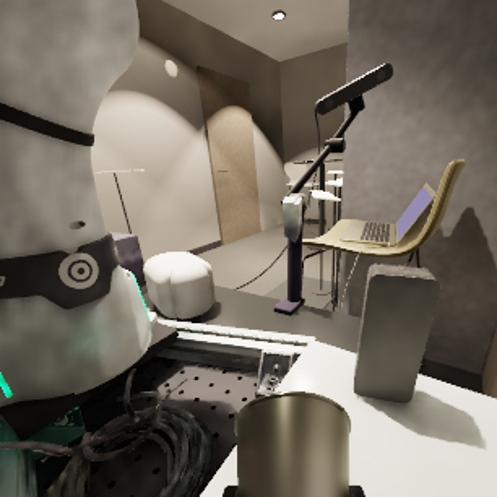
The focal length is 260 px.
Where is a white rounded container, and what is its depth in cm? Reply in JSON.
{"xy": [187, 296], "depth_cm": 47.2}
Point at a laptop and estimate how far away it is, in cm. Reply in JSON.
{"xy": [361, 228], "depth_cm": 116.7}
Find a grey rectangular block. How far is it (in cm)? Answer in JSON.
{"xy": [387, 294], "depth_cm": 21.1}
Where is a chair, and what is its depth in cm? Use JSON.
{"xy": [442, 195], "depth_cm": 75.3}
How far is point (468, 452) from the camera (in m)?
0.207
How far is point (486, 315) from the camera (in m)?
1.205
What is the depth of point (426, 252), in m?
1.246
